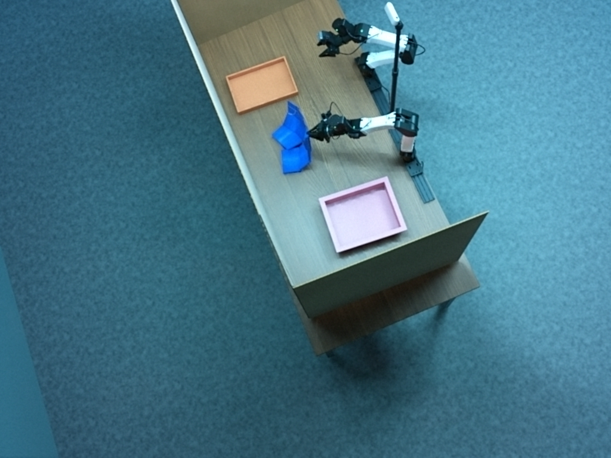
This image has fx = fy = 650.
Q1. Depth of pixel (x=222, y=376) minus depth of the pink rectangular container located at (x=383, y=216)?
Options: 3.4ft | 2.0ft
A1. 2.0ft

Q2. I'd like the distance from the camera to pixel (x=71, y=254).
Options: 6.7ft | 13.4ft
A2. 13.4ft

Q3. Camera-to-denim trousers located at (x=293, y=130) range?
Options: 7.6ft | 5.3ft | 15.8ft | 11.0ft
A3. 11.0ft

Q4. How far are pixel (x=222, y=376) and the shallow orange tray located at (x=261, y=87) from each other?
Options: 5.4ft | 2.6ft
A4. 5.4ft

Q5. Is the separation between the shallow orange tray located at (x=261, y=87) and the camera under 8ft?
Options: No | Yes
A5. No

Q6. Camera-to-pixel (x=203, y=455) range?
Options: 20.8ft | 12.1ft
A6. 12.1ft

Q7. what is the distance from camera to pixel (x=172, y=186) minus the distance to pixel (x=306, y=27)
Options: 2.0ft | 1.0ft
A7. 2.0ft

